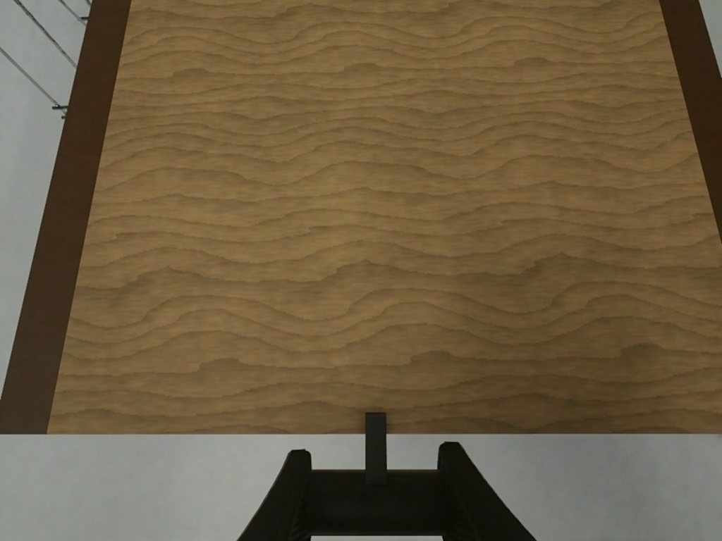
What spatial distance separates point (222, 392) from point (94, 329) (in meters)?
0.04

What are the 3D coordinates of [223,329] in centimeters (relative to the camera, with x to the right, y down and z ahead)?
(-4.2, 1.8, 11.9)

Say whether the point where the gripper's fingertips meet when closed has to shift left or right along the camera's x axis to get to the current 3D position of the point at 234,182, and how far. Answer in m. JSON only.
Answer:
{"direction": "left", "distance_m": 0.048}

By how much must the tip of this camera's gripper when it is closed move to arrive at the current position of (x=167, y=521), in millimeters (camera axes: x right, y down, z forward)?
(-123, 93, 118)

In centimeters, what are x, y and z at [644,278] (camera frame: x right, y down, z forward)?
(9.0, 0.3, 12.3)

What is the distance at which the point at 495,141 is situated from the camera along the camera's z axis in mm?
136

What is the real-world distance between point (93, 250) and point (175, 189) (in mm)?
32

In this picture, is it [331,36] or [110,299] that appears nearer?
[110,299]

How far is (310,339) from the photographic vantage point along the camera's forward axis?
4.66 inches

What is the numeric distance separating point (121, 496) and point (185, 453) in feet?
0.15

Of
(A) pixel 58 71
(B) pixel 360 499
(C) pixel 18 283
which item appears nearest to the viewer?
(B) pixel 360 499

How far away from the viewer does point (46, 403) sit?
0.374 ft

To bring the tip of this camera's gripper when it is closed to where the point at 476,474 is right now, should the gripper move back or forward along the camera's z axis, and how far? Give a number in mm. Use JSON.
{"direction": "back", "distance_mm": 19}

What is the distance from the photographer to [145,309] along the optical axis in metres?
0.12

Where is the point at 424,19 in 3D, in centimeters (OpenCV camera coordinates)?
(2.5, -9.8, 15.0)

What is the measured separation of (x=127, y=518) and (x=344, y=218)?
0.804 ft

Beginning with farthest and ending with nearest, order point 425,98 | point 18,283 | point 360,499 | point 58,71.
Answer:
point 58,71 → point 18,283 → point 425,98 → point 360,499

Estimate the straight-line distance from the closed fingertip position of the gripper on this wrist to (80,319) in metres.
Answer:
0.10

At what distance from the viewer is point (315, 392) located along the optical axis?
0.375 feet

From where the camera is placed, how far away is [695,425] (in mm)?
112

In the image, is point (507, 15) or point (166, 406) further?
point (507, 15)

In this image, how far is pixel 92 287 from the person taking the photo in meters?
0.12

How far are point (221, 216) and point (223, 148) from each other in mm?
26

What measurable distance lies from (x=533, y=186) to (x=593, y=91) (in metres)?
0.05

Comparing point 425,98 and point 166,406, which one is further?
point 425,98

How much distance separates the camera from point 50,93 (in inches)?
11.96

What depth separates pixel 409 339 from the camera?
118mm
